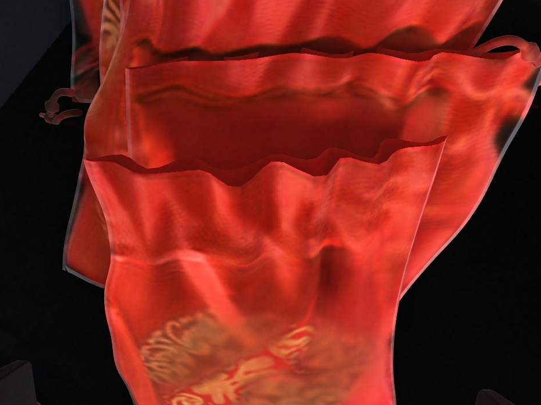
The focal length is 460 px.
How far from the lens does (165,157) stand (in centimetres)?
13.5

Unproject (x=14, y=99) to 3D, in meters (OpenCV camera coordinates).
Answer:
(-0.106, -0.043, 0.192)

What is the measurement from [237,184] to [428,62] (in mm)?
57

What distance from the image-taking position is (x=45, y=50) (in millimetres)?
189

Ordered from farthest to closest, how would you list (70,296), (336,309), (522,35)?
(70,296) → (522,35) → (336,309)

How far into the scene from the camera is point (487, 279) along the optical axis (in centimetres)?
17.6

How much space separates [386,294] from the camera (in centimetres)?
14.6

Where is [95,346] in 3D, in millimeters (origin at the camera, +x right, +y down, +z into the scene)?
(-73, 60, 196)

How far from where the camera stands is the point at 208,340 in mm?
152

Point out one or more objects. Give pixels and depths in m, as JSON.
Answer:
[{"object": "red drawstring pouch", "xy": [280, 360], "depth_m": 0.154}]

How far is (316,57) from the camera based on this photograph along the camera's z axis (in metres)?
0.113

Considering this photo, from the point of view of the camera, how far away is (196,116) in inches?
4.94

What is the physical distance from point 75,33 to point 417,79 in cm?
12.6

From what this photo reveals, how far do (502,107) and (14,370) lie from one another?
0.140m

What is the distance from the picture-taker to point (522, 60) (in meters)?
0.127

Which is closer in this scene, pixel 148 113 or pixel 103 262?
pixel 148 113

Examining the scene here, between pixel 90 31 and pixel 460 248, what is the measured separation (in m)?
0.159

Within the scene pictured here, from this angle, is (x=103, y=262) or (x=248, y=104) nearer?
(x=248, y=104)
